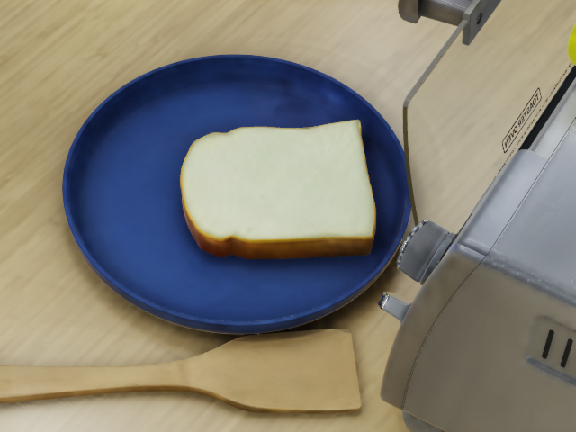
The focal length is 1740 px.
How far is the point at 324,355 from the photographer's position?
3.767 feet

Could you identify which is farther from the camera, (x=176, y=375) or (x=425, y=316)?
(x=176, y=375)

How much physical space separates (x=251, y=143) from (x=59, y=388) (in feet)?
0.762

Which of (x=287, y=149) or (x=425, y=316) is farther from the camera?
(x=287, y=149)

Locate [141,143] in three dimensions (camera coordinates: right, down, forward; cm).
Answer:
(-10.6, -5.2, 125.6)

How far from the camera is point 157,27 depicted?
133.3 centimetres

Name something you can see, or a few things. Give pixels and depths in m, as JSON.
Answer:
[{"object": "wooden spatula", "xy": [268, 376], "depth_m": 1.133}, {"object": "white bread slice", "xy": [311, 182], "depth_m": 1.214}]

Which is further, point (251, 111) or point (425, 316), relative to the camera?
point (251, 111)

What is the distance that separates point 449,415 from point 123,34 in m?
0.456

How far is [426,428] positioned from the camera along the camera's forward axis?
1.059 meters

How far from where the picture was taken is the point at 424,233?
98.6 centimetres

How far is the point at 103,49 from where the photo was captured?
4.318 feet

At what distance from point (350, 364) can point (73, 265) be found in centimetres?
20.4

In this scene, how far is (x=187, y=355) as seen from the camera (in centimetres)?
114.9

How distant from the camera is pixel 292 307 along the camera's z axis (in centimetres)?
117.3

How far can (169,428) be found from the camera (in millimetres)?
1113

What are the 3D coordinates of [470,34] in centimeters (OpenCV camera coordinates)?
(10.8, -10.8, 103.2)

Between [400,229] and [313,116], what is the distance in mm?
133
